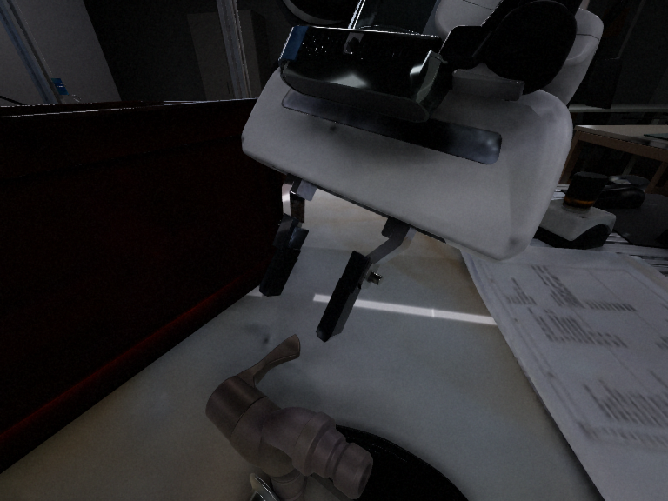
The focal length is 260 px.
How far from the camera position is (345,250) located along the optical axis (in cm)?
40.1

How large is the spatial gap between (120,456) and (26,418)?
2.60 inches

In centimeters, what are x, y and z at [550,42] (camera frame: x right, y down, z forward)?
(6.7, -6.4, 8.2)

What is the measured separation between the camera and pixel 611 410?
195mm

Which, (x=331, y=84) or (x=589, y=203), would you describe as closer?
(x=331, y=84)

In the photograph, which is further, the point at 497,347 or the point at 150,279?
the point at 497,347

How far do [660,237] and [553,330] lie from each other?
322 mm

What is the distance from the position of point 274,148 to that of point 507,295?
0.971 feet

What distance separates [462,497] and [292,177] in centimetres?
21.7

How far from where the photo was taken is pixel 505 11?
0.318 ft

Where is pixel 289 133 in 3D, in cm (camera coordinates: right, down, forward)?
(-3.1, -8.0, 18.1)

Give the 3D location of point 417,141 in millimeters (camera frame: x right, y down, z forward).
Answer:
(45, -59, 143)

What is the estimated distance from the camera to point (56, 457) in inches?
7.08

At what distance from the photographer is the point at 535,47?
8.3cm

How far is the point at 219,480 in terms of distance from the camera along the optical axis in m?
0.17

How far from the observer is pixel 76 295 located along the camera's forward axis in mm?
185

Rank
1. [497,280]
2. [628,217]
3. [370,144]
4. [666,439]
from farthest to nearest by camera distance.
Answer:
[628,217] > [497,280] > [666,439] > [370,144]

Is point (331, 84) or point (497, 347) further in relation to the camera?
point (497, 347)

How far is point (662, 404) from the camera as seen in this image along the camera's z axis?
19.8 cm

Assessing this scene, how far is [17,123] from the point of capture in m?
0.14

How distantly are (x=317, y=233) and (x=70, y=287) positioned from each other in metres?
0.31

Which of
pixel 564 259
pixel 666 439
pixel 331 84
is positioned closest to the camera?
pixel 331 84

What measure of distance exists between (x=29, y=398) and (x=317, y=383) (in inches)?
7.78
